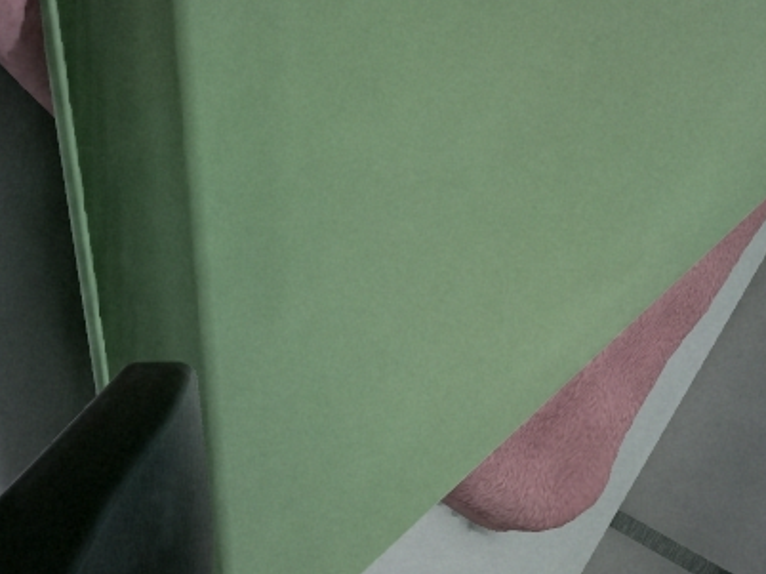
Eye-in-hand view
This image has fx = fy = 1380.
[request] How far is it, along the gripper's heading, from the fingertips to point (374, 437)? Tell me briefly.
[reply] Something like 8.3 cm.
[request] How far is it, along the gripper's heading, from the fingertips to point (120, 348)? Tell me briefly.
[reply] Something like 5.5 cm.
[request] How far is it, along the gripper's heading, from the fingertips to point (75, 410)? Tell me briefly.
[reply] Something like 6.8 cm.
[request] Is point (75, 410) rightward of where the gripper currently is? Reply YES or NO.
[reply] NO
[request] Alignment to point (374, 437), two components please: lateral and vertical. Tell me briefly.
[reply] About 2.0 cm left and 6.5 cm down.
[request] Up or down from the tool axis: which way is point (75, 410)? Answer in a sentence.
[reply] It's down.
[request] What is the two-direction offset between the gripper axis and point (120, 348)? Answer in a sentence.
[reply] Shift 4.9 cm left and 2.8 cm down.
